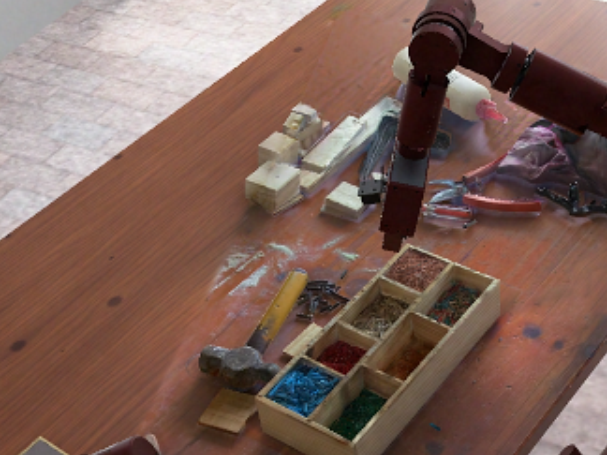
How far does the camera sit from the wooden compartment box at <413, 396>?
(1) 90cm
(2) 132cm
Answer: (2)
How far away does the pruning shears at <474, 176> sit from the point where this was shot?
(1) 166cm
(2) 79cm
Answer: (1)
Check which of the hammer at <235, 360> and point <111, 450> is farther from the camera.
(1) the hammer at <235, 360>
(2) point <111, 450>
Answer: (1)
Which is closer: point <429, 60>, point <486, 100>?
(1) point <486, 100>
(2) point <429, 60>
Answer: (2)
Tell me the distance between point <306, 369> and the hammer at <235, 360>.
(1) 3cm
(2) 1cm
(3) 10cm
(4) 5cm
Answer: (3)
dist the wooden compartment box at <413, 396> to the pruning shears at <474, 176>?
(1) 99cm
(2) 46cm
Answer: (2)
